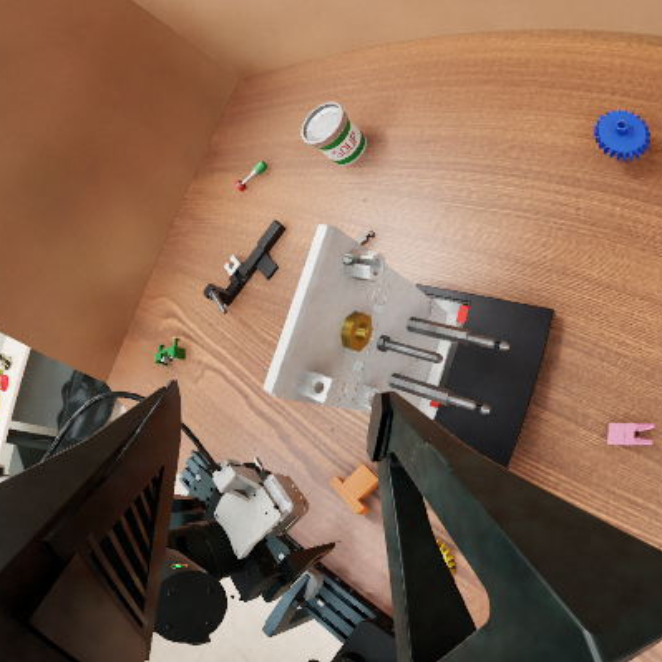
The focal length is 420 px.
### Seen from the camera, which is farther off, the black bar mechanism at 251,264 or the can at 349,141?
the black bar mechanism

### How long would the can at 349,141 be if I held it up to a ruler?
9.8 cm

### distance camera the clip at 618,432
27.1 cm

